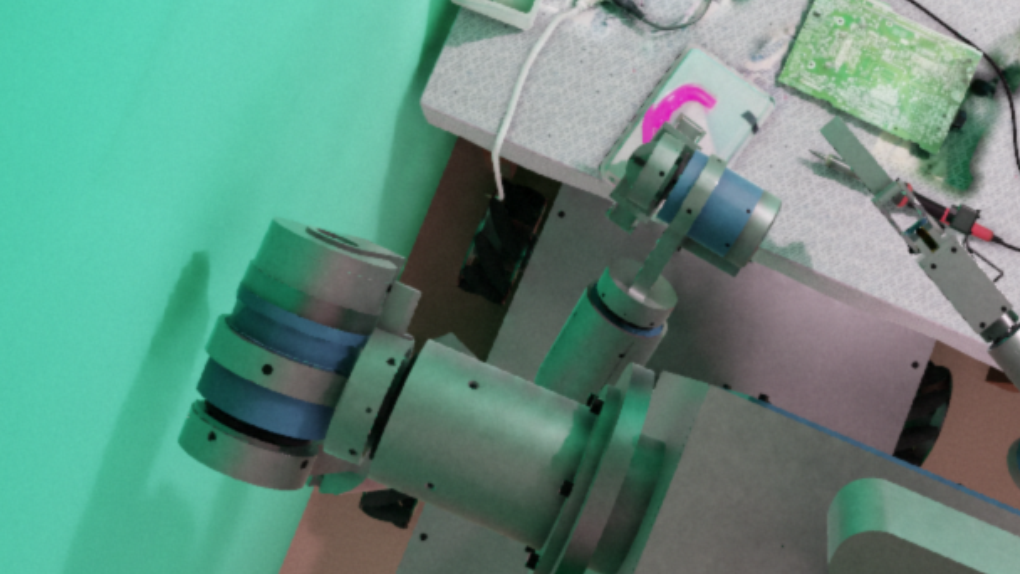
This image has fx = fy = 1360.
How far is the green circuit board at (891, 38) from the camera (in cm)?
143.0
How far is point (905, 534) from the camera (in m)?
0.60
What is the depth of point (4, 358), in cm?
61.2
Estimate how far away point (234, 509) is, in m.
1.41
